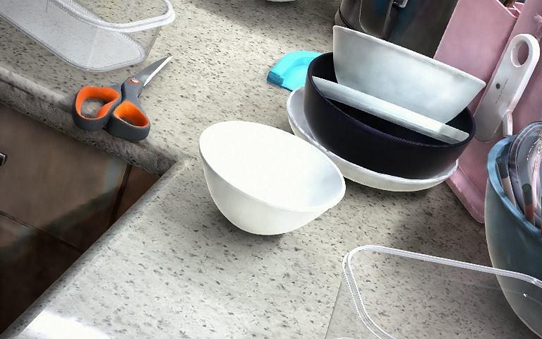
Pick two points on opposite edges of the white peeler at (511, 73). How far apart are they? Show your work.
Real size ≈ 11.1 cm
Edges: (487, 142), (525, 33)
Apparent size = √((525 − 487)² + (142 − 33)²) = 115 px
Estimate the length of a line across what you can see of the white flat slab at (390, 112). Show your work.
Real size ≈ 14.6 cm
Edges: (314, 83), (463, 140)
Apparent size = √((463 − 314)² + (140 − 83)²) = 160 px
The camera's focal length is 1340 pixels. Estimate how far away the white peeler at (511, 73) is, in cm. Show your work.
Distance from the camera = focal length × real size ÷ apparent size = 1340 × 11.1 ÷ 115 = 129.3 cm
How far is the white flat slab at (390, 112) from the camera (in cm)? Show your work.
Distance from the camera = focal length × real size ÷ apparent size = 1340 × 14.6 ÷ 160 = 122.3 cm
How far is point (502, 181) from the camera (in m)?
1.075
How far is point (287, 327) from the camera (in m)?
1.032
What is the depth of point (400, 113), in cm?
118.7
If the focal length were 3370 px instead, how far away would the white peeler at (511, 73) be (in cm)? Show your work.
Distance from the camera = focal length × real size ÷ apparent size = 3370 × 11.1 ÷ 115 = 325.3 cm
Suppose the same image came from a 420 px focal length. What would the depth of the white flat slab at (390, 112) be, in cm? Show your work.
Distance from the camera = focal length × real size ÷ apparent size = 420 × 14.6 ÷ 160 = 38.3 cm
